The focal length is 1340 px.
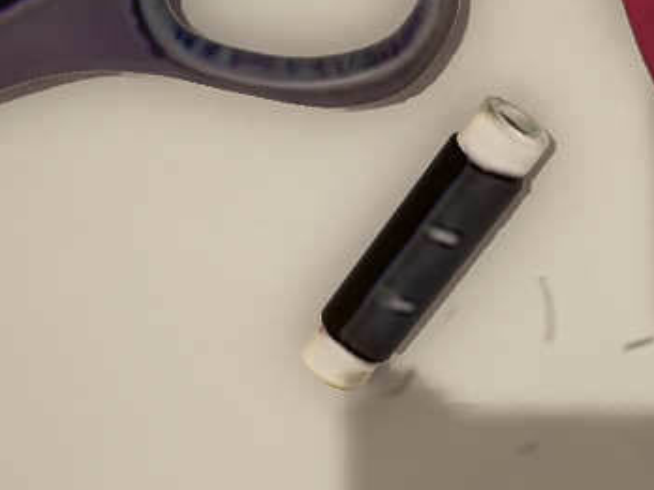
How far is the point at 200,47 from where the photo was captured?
0.743 feet

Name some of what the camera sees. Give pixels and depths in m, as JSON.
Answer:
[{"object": "black thread spool", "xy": [356, 342], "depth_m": 0.243}]

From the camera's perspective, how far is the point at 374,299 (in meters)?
0.239

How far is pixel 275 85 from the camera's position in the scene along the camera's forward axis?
225 millimetres

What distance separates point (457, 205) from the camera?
22.9 centimetres

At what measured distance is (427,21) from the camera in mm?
218

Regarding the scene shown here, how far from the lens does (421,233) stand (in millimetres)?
233
